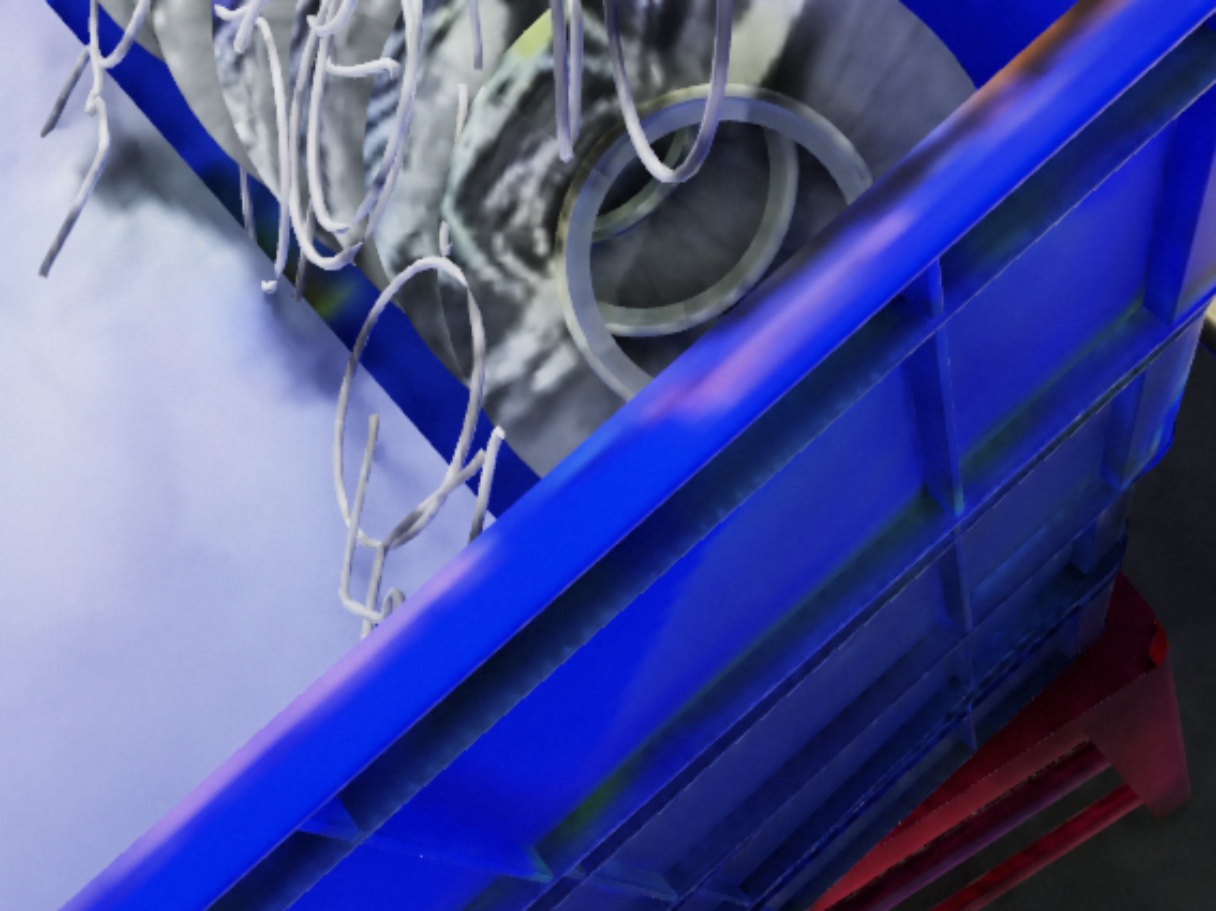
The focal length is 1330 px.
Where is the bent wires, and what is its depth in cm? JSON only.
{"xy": [412, 16], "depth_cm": 25.3}
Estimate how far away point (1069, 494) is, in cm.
39.5
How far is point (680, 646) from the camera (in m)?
0.261
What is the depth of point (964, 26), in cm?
30.8
